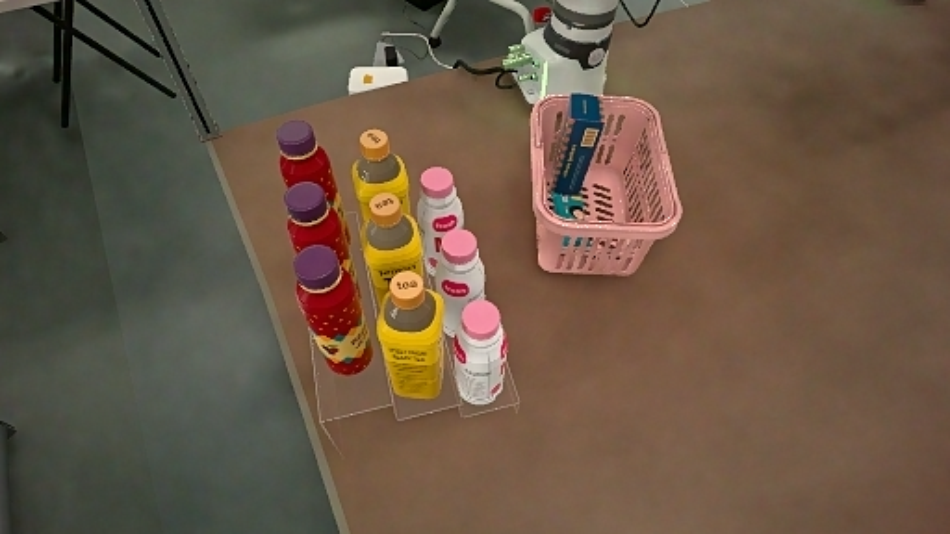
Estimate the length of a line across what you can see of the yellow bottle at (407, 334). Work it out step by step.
Actual span ≈ 6.2 cm
Edges: (378, 334), (443, 334)
Span in the image = 443 − 378 = 65 px
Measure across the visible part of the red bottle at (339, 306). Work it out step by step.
Actual span ≈ 4.9 cm
Edges: (308, 321), (357, 298)
Span in the image = √((357 − 308)² + (321 − 298)²) = 54 px
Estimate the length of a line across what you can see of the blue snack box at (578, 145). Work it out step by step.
Actual span ≈ 6.0 cm
Edges: (558, 140), (595, 150)
Span in the image = √((595 − 558)² + (150 − 140)²) = 38 px
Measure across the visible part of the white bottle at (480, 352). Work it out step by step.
Actual span ≈ 5.6 cm
Edges: (455, 352), (506, 352)
Span in the image = 506 − 455 = 51 px
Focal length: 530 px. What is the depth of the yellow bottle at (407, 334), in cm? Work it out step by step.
Depth = focal length × actual span ÷ span in the image = 530 × 6.2 ÷ 65 = 50.6 cm
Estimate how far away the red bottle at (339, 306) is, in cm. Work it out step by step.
Depth = focal length × actual span ÷ span in the image = 530 × 4.9 ÷ 54 = 48.1 cm
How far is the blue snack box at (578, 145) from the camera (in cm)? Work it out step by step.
Depth = focal length × actual span ÷ span in the image = 530 × 6.0 ÷ 38 = 83.7 cm
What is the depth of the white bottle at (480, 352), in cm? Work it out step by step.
Depth = focal length × actual span ÷ span in the image = 530 × 5.6 ÷ 51 = 58.2 cm
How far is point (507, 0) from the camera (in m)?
1.97
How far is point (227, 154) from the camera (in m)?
0.98
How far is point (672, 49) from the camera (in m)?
1.22
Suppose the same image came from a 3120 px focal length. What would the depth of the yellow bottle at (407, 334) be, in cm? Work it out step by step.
Depth = focal length × actual span ÷ span in the image = 3120 × 6.2 ÷ 65 = 297.6 cm
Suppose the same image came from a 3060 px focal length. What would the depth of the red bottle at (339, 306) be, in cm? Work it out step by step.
Depth = focal length × actual span ÷ span in the image = 3060 × 4.9 ÷ 54 = 277.7 cm
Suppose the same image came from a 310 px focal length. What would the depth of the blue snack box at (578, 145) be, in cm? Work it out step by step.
Depth = focal length × actual span ÷ span in the image = 310 × 6.0 ÷ 38 = 48.9 cm
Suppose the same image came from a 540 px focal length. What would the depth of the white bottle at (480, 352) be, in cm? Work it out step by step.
Depth = focal length × actual span ÷ span in the image = 540 × 5.6 ÷ 51 = 59.3 cm
